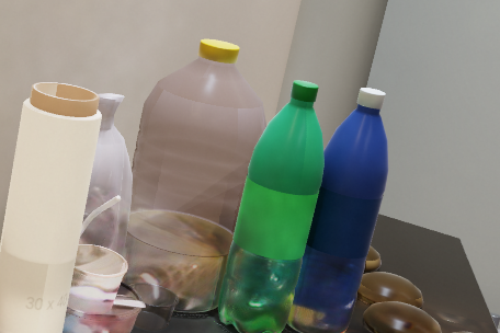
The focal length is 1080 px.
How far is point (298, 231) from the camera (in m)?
1.298
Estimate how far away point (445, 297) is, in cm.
163.0
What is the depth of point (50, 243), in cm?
106.0
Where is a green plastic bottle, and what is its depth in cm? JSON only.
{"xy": [275, 255], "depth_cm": 129.9}
